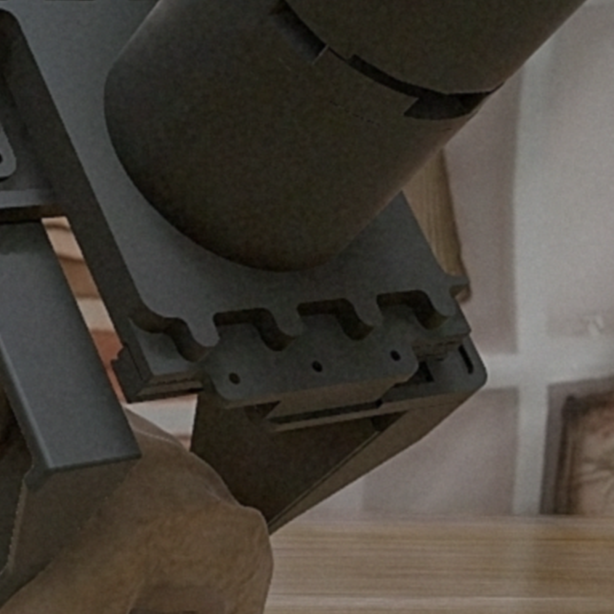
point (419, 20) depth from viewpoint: 0.348 meters.
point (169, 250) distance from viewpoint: 0.389 meters.
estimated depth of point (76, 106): 0.397 meters.
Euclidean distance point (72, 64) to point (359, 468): 0.110 meters.
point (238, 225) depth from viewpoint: 0.389 meters.
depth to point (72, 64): 0.402 meters.
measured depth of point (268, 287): 0.398 meters.
